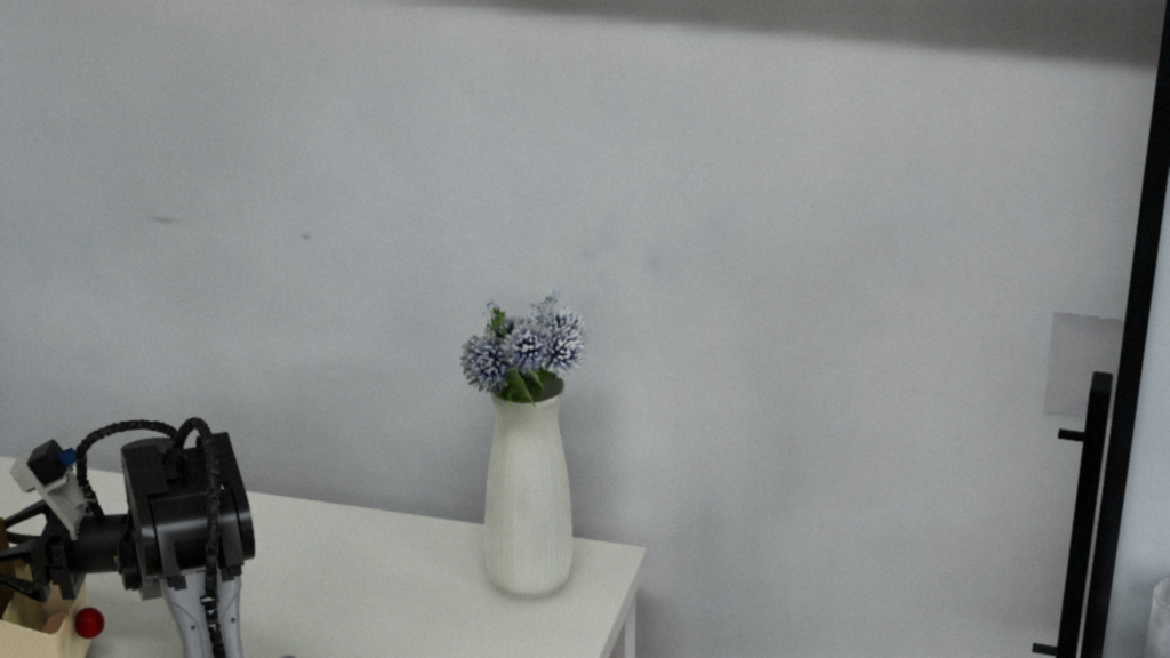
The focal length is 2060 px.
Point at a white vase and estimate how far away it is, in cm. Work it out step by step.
Location: (523, 556)
Edges: (486, 484), (568, 484)
Apparent size = 568 - 486 = 82 px
Actual size ~ 8.7 cm
Distance = focal length * actual size / apparent size = 2060 * 8.7 / 82 = 218.6 cm
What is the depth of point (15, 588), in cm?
200.7
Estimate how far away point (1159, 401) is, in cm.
182.3
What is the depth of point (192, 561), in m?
1.701
